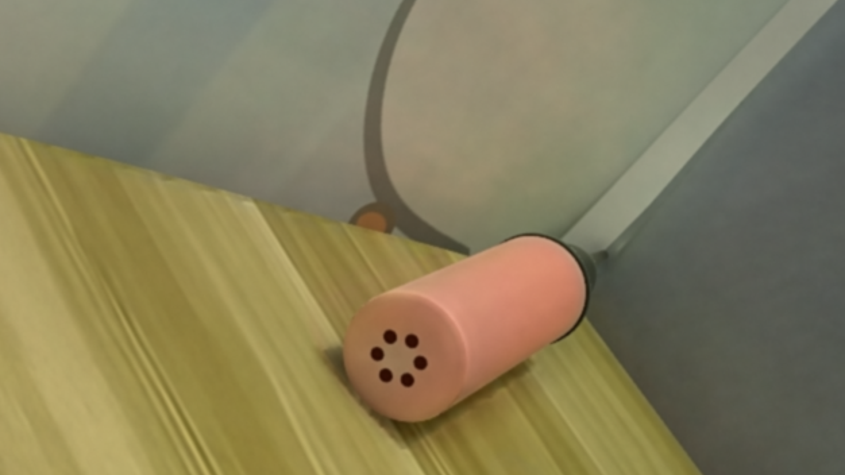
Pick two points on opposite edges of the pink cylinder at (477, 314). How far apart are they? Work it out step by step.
Physical size ≈ 4.6 cm
Endpoints: (452, 264), (506, 371)
Size in pixels = sqrt((506 - 452)^2 + (371 - 264)^2) = 120 px
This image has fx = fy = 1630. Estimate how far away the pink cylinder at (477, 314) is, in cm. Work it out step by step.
Depth = focal length * physical size / size in pixels = 1630 * 4.6 / 120 = 62.5 cm
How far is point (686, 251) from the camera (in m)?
0.789
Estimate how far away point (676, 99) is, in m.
0.742
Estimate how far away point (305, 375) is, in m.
0.586
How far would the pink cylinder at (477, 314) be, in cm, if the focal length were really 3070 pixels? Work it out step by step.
Depth = focal length * physical size / size in pixels = 3070 * 4.6 / 120 = 117.7 cm
